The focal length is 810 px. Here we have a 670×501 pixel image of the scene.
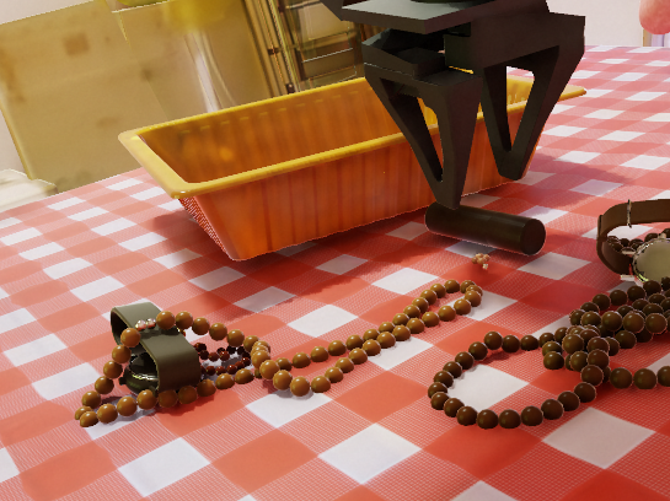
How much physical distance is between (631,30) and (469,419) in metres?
1.582

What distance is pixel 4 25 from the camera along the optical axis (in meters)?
1.938

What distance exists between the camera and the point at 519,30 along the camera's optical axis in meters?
0.361

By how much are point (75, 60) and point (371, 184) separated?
1756 mm

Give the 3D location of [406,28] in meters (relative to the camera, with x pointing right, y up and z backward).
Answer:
(0.030, 0.093, -0.342)

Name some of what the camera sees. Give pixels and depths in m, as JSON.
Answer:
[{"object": "brown bead strand", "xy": [403, 324], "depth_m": 0.356}, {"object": "dark bead strand", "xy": [587, 394], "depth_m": 0.276}, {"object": "yellow plastic tray", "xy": [317, 144], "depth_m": 0.623}, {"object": "dark cylinder", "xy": [514, 236], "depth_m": 0.400}]

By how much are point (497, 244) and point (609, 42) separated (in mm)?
1465

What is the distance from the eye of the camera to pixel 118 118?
2.104 m

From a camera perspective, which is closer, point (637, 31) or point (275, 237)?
point (275, 237)

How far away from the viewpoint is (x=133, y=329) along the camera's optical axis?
0.339 m

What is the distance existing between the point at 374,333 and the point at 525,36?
0.492ft

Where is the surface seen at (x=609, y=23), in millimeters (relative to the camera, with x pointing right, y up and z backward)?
(580, 479, -1708)

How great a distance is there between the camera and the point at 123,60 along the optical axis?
6.900 ft

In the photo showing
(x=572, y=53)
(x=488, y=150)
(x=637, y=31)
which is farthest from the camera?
(x=637, y=31)

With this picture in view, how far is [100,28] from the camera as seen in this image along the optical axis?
6.771 ft

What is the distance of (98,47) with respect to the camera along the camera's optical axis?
2065 millimetres

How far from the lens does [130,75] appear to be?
2116 mm

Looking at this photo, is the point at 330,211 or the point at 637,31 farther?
the point at 637,31
